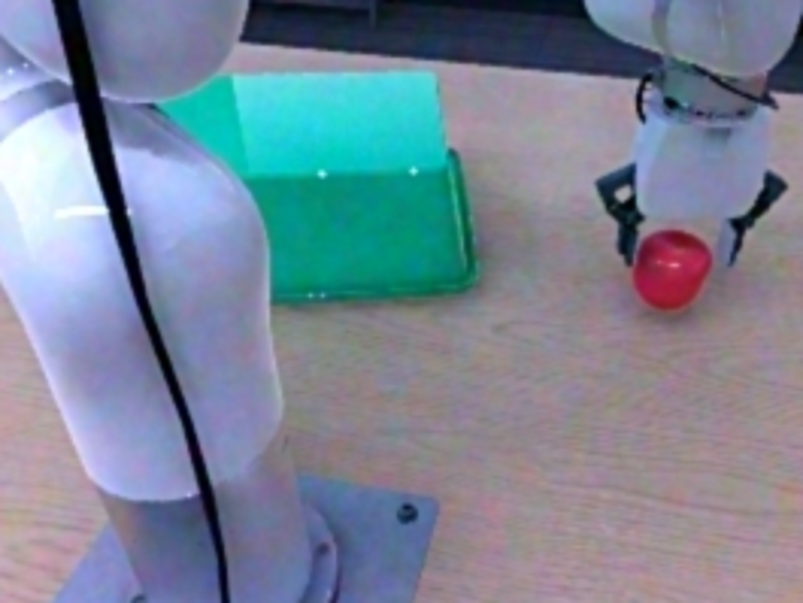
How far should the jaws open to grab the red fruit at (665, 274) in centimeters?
Roughly 6.5 centimetres.

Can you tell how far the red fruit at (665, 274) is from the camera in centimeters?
Roughly 66.2 centimetres.

